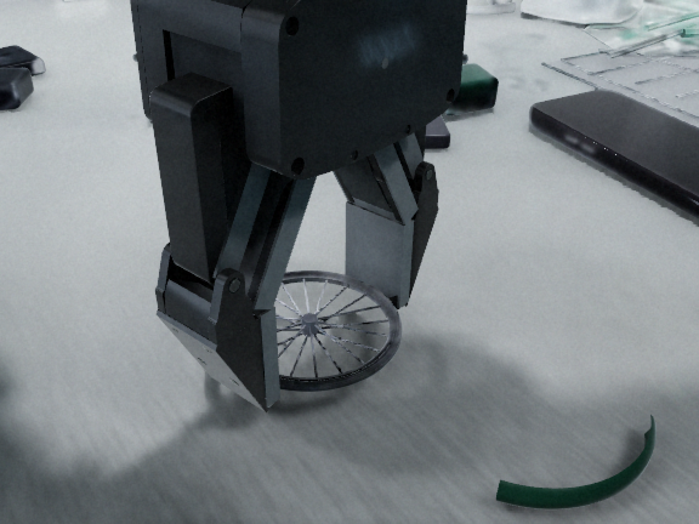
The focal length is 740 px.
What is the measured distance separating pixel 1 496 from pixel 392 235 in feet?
0.485

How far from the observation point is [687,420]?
24.7 centimetres

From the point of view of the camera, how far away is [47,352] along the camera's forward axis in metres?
0.276

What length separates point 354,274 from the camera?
28.7 cm

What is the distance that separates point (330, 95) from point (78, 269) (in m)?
0.186

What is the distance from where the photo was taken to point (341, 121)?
0.189 metres

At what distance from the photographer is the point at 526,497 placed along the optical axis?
21.1 cm

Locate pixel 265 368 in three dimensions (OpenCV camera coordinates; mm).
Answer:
(-25, 32, 224)

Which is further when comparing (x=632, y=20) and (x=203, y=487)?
(x=632, y=20)

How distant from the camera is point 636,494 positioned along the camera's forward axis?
0.220 meters

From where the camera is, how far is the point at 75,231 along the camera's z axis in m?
0.352

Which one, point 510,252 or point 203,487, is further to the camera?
point 510,252

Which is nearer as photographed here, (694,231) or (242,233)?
(242,233)

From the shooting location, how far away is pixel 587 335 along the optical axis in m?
0.286

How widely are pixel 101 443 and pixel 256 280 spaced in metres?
0.079

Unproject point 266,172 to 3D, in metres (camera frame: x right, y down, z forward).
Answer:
(-0.022, -0.024, 0.200)

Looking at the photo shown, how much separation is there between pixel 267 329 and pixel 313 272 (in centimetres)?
7.5
